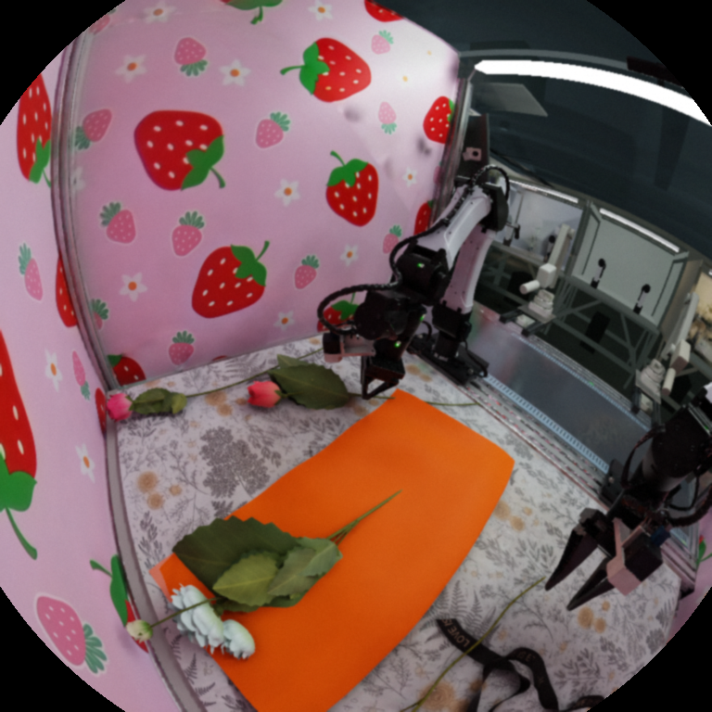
Which is farther out, pixel (460, 443) or the black ribbon @ (487, 657)? pixel (460, 443)
What depth would a depth sensor at the camera report for the white fake flower @ (242, 551)? 0.27m
camera to the pink fake flower @ (157, 403) distance pls 0.46m
How far back from the lens is pixel (267, 507)? 0.37m
What's the distance from my viewpoint to the pink coral fake rose @ (321, 382)? 0.57m
Which is the more distant of pixel (373, 269) and pixel (337, 402)? pixel (373, 269)
Compute the depth of pixel (393, 668) in camera coordinates. 0.20m
